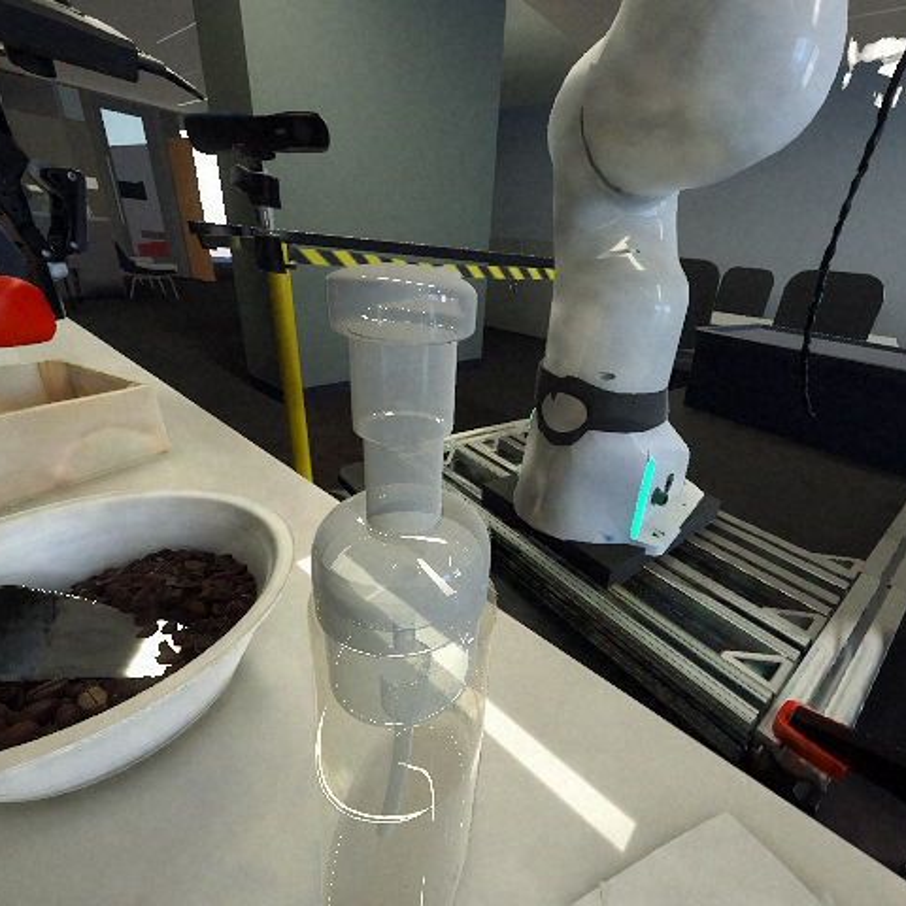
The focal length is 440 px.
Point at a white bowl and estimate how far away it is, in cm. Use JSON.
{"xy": [155, 716], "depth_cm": 15.1}
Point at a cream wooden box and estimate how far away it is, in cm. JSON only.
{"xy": [50, 436], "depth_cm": 31.5}
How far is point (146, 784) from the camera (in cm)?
16.4
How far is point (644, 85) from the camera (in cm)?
23.7
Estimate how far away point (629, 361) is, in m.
0.335
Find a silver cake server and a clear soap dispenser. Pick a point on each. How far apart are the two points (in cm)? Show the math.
Silver cake server: pixel (21, 644), depth ≈ 17.7 cm
Clear soap dispenser: pixel (406, 846), depth ≈ 11.1 cm
Offset across the image ≈ 17.1 cm
Depth offset = 17.7 - 11.1 = 6.6 cm
Straight-line distance = √(offset across the image² + depth offset²) = √(17.1² + 6.6²) = 18.3 cm
